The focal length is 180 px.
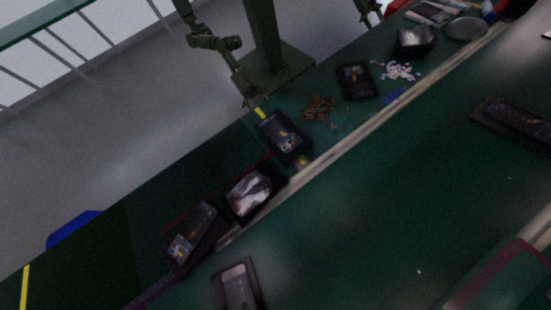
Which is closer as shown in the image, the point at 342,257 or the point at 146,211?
the point at 342,257

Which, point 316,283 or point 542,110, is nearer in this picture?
point 316,283

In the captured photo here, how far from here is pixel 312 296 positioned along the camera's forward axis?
43.0 cm

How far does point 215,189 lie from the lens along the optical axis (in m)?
0.608

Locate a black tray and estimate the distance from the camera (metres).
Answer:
(220,226), 0.526 metres

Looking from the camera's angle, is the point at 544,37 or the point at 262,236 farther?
the point at 544,37

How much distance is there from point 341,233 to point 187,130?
1.772 m

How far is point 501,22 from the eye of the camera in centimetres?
67.5

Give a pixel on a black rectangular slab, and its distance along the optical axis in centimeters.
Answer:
[358,76], 68.8 centimeters

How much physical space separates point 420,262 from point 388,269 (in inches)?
2.96

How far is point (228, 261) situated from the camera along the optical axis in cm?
50.1

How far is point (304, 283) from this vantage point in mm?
444

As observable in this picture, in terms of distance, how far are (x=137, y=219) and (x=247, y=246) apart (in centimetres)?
41.9

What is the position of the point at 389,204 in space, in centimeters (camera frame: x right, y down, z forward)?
(31.3, 13.5, 48.4)

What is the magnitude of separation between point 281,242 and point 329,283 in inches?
5.87

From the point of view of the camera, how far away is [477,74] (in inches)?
23.76

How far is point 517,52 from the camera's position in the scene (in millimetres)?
609

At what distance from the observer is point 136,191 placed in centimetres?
67.0

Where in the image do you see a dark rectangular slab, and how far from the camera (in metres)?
(240,290), 0.456 metres

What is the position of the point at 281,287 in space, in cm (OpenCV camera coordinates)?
(1.6, 33.9, 45.0)
